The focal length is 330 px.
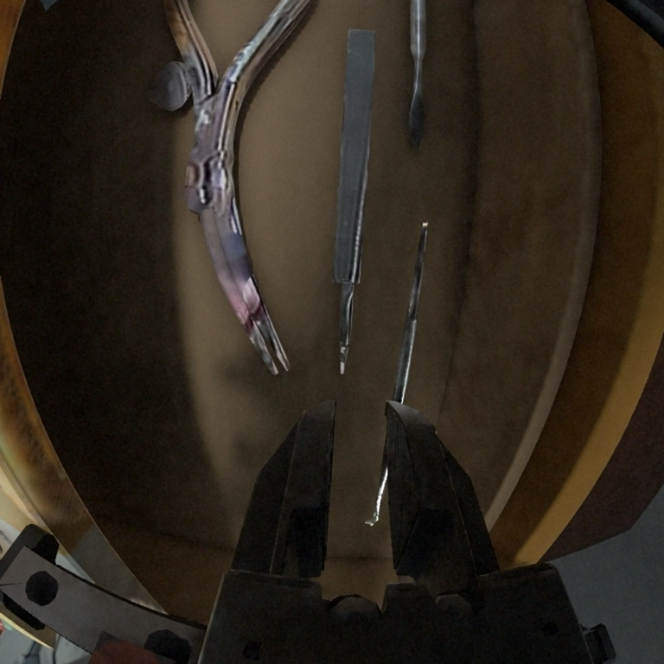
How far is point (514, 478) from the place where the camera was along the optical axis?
76 millimetres

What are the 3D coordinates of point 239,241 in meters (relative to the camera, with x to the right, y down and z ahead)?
(-0.031, -0.030, 0.104)

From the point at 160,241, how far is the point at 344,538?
18.9cm

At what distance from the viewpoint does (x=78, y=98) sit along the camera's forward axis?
85 mm

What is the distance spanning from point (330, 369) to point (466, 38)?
0.477 feet

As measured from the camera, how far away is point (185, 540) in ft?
0.593

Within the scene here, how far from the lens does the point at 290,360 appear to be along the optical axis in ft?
0.423

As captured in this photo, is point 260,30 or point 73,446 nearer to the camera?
point 260,30

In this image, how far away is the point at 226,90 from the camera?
0.268 ft

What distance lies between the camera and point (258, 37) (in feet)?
0.245

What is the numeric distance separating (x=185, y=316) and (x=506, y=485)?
128 mm

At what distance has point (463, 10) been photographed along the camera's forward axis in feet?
0.248

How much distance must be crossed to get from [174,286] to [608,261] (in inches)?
5.40

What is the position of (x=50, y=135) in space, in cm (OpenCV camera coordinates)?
(-12.8, -9.0, 9.0)

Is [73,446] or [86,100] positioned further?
[73,446]

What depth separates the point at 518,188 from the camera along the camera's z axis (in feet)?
0.246

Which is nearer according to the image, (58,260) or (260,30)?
(260,30)
